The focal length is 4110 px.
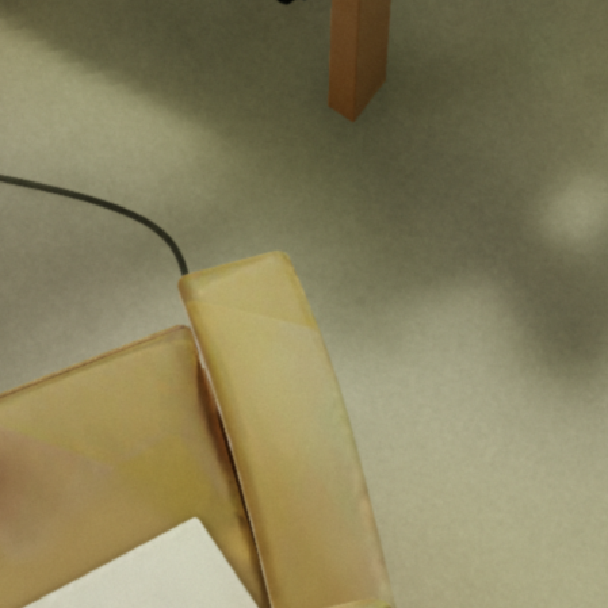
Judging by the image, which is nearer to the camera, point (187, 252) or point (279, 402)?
point (279, 402)

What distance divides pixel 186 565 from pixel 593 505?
70.3 centimetres

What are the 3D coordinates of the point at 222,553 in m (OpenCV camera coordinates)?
(-0.092, 0.282, 4.663)

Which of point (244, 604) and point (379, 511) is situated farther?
point (379, 511)

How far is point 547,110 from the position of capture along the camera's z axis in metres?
5.32

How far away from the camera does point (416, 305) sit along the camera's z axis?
5.23 meters

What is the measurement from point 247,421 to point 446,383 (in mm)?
742

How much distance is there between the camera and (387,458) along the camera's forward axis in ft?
16.93

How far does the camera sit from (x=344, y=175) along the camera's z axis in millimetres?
5284

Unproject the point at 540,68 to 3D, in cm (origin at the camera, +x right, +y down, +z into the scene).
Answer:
(30.7, -30.5, 533.4)

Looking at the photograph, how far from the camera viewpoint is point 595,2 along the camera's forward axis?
536.5 centimetres

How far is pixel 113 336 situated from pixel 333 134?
39.2cm

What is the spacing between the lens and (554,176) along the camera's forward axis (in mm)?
5286

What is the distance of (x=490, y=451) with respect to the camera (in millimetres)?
5165

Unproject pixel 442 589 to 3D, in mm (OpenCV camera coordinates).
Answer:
(172, 355, 5106)

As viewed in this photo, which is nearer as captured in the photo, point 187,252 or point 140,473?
point 140,473

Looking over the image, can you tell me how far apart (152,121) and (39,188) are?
172 mm

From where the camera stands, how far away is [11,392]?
186.05 inches

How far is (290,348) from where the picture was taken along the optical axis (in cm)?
452.5

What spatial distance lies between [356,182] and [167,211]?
9.69 inches

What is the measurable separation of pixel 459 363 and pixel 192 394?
578mm
